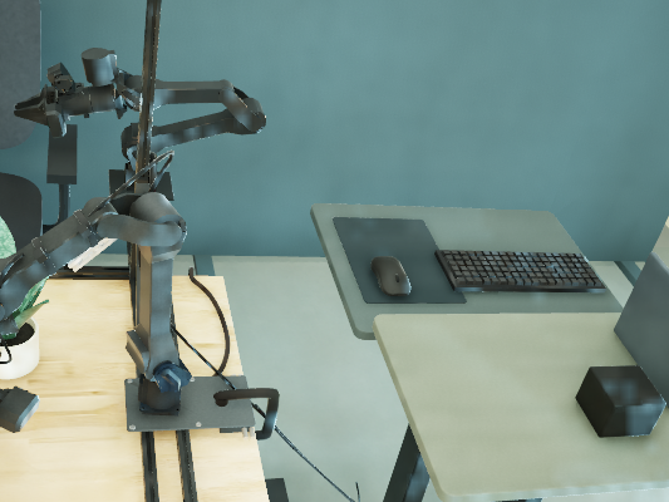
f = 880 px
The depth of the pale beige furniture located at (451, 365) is 1.52 m.
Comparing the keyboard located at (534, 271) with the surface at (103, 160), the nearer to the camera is the keyboard located at (534, 271).
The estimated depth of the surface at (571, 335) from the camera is 1.65 m.
